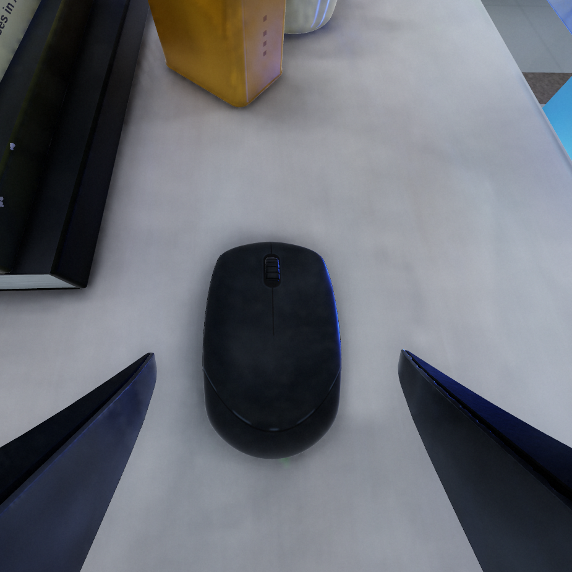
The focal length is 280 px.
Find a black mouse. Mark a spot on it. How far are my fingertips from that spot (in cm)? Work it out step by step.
Where the fingertips would meet: pixel (277, 366), depth ≈ 10.3 cm
Black mouse: pixel (289, 402), depth ≈ 10.4 cm
Ahead = object depth - fingertip depth = 10.4 - 10.3 = 0.1 cm
Right of the fingertips ≈ 0.4 cm
Down from the fingertips ≈ 1.4 cm
Straight-line distance = sqrt(ahead^2 + right^2 + down^2) = sqrt(0.1^2 + 0.4^2 + 1.4^2) = 1.5 cm
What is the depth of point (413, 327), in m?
0.150
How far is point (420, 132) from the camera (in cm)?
20.4
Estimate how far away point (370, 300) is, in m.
0.155
